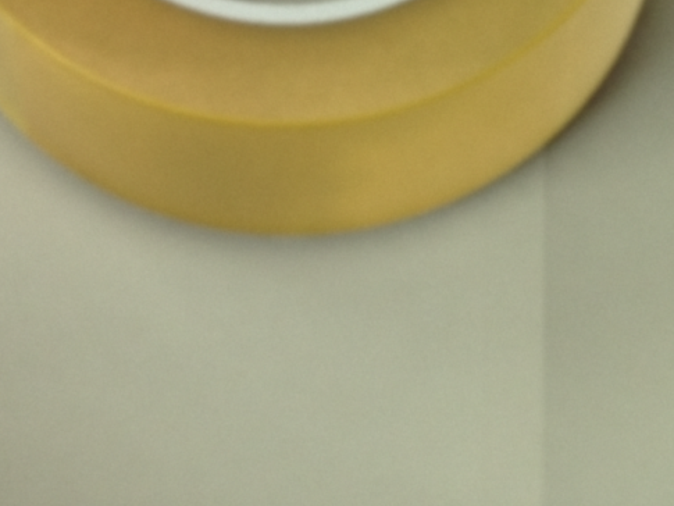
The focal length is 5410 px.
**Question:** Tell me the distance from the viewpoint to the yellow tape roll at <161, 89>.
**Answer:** ~76.9 cm

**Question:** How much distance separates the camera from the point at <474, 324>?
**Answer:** ~80.0 cm

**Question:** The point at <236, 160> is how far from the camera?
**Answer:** ~77.9 cm

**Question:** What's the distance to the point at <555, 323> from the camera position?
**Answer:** ~80.1 cm

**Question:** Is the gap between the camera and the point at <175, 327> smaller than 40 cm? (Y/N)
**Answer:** N

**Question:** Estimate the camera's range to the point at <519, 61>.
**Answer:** ~77.2 cm

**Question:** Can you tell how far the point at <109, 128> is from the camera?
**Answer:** ~78.3 cm

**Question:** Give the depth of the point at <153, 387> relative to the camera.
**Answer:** ~79.6 cm

